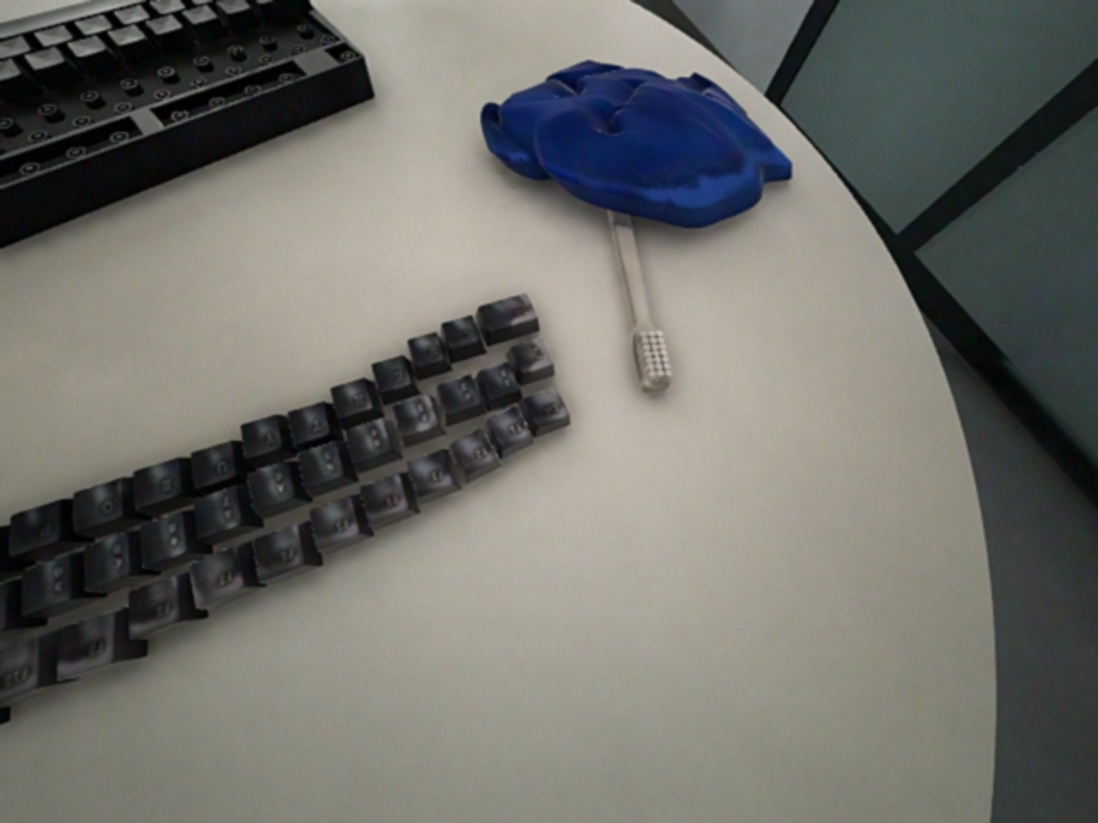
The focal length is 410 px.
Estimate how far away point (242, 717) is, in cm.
13.6
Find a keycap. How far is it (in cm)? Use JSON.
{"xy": [534, 360], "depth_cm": 18.4}
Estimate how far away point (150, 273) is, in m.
0.196
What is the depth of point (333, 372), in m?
0.185
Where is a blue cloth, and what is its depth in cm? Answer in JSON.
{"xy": [594, 144], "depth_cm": 20.0}
